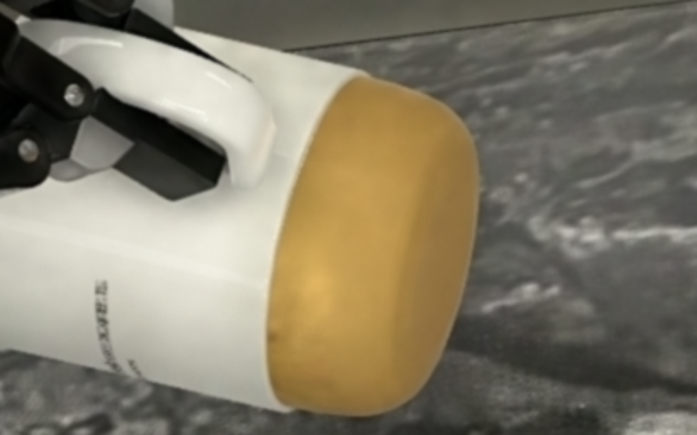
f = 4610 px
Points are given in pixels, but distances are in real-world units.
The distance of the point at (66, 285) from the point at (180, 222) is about 3.5 cm.
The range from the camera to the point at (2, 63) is 105.3 cm.
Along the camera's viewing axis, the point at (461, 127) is 113.3 cm out.
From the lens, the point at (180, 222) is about 110.6 cm away.
